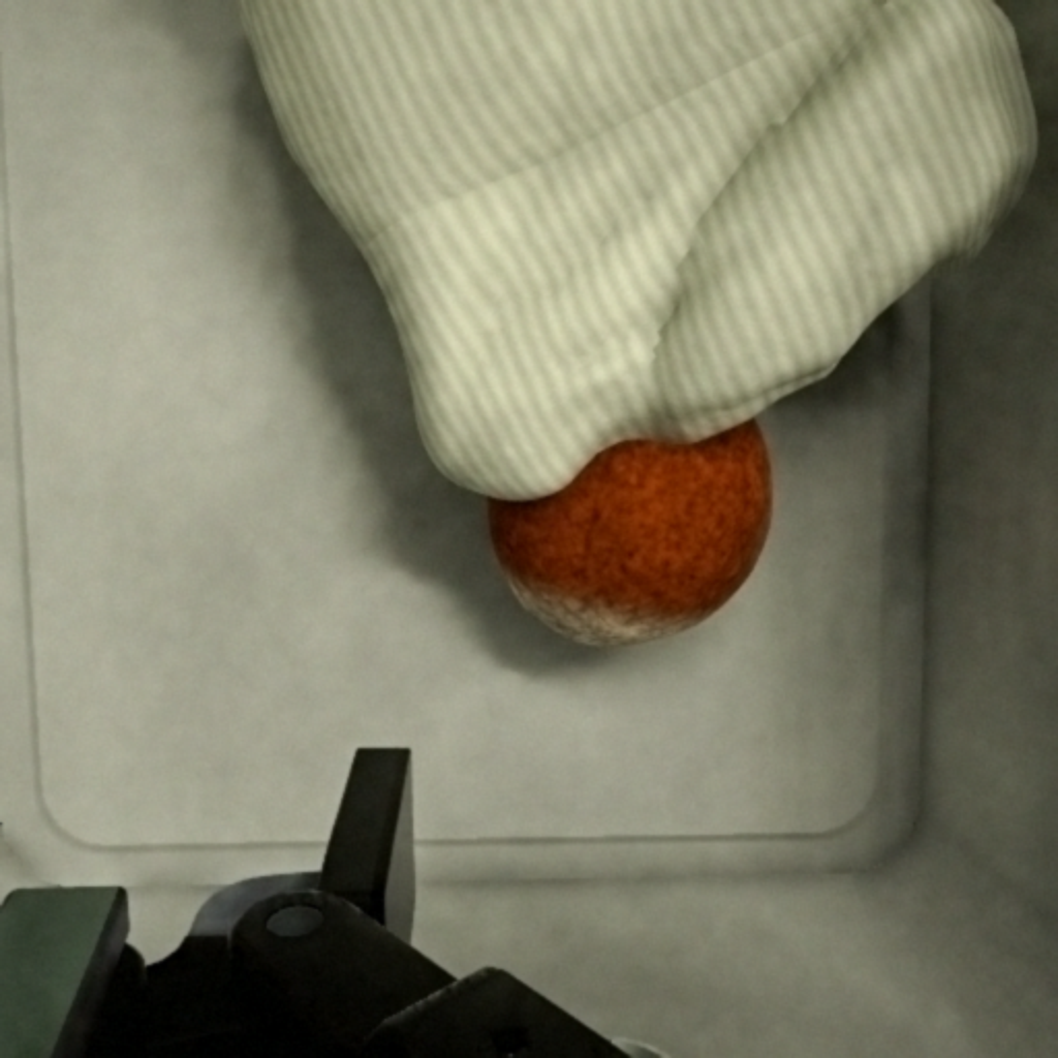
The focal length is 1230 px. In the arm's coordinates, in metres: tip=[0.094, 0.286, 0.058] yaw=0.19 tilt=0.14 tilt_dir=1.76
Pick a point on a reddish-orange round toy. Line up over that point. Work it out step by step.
Reddish-orange round toy: at (654, 558)
Going straight down, the gripper lands at: (642, 618)
Offset right in the image ≈ 0.001 m
Offset up in the image ≈ 0.015 m
Image right, in the arm's axes = (cos(yaw), sin(yaw)) = (cos(0.19), sin(0.19)) = (0.982, 0.189)
Image up, in the arm's axes = (-sin(yaw), cos(yaw)) = (-0.189, 0.982)
Move = offset right × image right + offset up × image up = 0.001 × (0.982, 0.189) + 0.015 × (-0.189, 0.982) = (-0.002, 0.015) m
New position = tip + move = (0.094, 0.286) + (-0.002, 0.015) = (0.092, 0.301) m
Length of the move = √((-0.002)² + 0.015²) = 0.015 m
Lined up before moving (within 0.02 m)? 0.015 < 0.02, so yes
